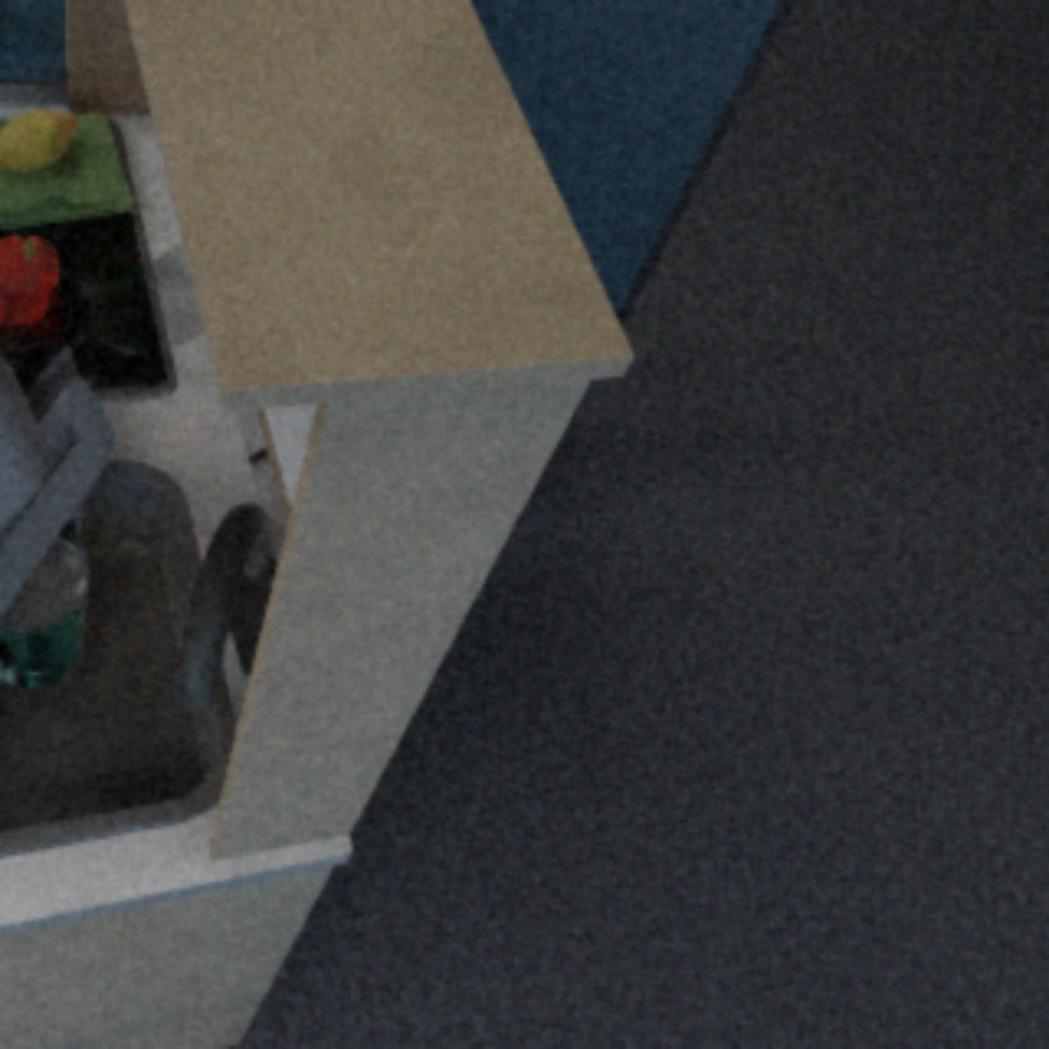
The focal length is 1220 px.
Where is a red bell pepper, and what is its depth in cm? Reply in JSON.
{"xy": [14, 290], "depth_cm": 79.7}
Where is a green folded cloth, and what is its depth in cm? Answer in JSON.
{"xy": [73, 175], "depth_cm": 90.0}
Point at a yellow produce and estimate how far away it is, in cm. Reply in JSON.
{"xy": [34, 129], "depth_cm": 87.1}
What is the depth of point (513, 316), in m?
0.33
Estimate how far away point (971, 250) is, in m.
2.16
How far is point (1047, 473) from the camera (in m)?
1.89
